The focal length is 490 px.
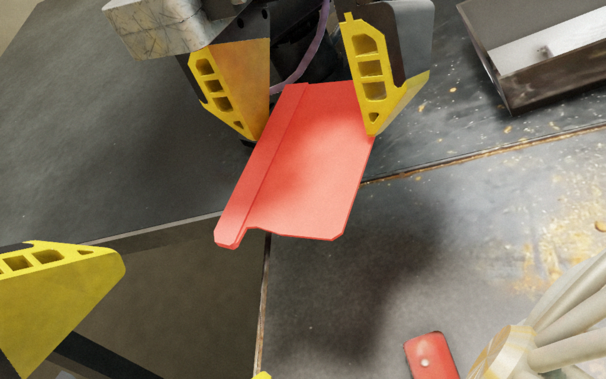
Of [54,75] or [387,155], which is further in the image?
[54,75]

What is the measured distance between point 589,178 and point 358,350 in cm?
20.3

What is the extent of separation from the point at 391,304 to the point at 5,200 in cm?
56.0

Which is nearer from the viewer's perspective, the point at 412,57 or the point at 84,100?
the point at 412,57

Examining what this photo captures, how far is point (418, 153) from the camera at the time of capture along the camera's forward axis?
1.375ft

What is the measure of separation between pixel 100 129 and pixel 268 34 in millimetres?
448

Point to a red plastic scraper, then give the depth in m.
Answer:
[295, 176], 0.258 m

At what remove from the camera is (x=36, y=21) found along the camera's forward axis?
107.3 centimetres

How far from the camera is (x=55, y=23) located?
101.0 cm

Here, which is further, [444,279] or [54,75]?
[54,75]

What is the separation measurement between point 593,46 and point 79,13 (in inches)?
37.62

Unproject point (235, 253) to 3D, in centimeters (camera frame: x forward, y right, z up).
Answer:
(165.7, -23.1, -21.9)

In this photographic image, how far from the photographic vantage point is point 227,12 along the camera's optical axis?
17.4cm

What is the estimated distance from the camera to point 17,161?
0.706 meters

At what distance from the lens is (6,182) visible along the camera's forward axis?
0.681 m

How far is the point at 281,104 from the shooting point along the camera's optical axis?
299mm

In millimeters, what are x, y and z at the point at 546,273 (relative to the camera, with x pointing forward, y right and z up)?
(317, 159, -55)

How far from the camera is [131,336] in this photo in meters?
1.620
